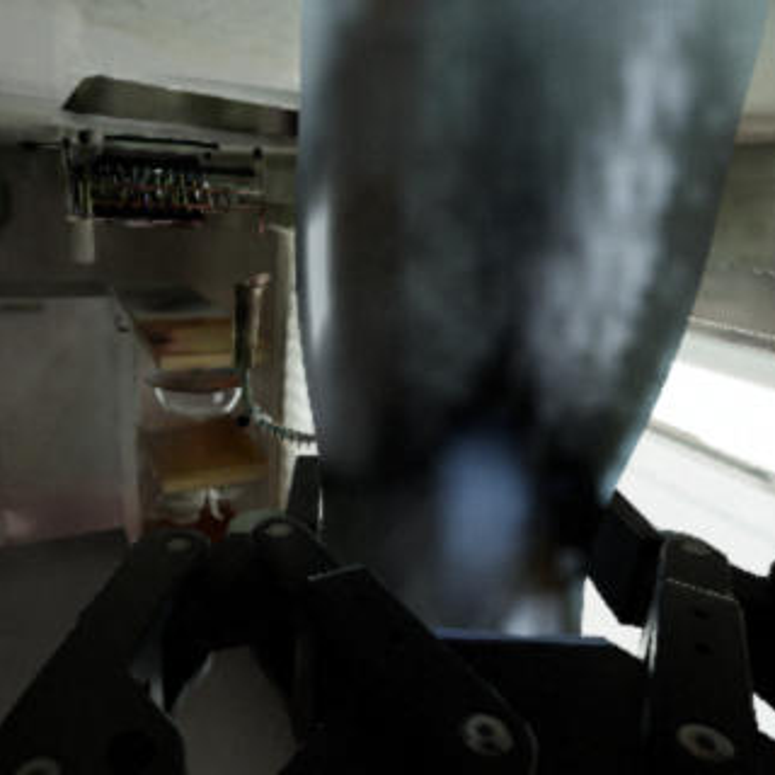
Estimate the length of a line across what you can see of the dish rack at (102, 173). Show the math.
True size ≈ 39.3 cm
Opposite edges: (68, 174), (261, 189)
Size in pixels = sqrt((261 - 68)^2 + (189 - 174)^2) = 194 px
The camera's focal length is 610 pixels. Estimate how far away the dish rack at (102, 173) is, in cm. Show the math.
Distance from the camera = focal length * true size / size in pixels = 610 * 39.3 / 194 = 123.6 cm
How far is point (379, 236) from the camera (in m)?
0.099
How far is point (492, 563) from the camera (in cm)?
12.0
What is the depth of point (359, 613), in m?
0.089
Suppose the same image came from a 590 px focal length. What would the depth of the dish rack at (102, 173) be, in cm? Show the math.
Distance from the camera = focal length * true size / size in pixels = 590 * 39.3 / 194 = 119.5 cm
